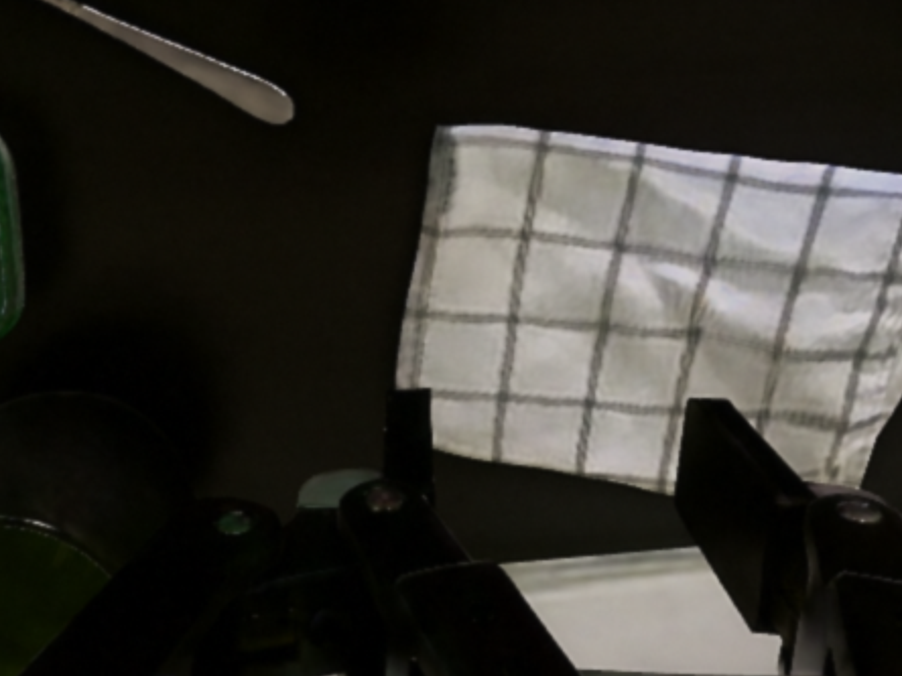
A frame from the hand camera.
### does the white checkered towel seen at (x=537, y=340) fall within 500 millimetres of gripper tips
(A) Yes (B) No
A

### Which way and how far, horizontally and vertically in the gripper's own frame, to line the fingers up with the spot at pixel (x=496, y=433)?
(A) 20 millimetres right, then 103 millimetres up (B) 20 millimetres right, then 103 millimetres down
B

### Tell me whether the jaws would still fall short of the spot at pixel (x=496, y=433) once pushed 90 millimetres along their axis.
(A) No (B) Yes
B

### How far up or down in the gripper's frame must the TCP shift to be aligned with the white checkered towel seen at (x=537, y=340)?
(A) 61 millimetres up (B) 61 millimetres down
B

